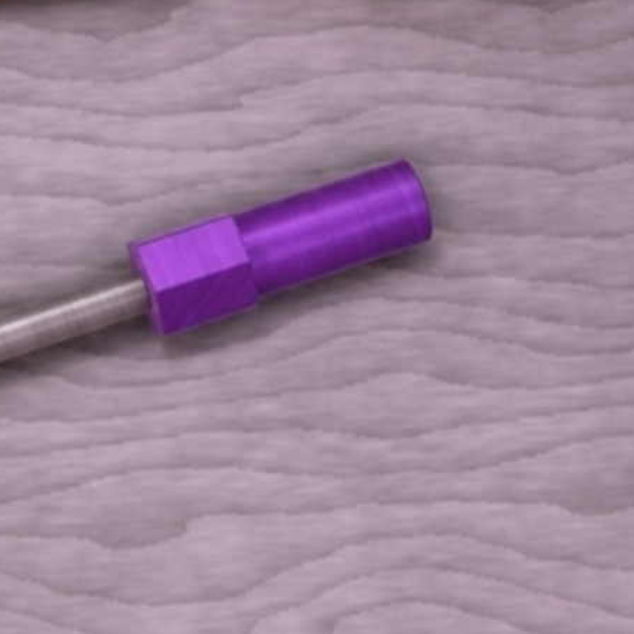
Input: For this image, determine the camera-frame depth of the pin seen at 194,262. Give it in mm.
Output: approx. 584 mm
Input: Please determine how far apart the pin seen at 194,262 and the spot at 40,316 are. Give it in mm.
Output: approx. 22 mm
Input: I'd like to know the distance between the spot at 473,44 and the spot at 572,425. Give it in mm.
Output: approx. 60 mm
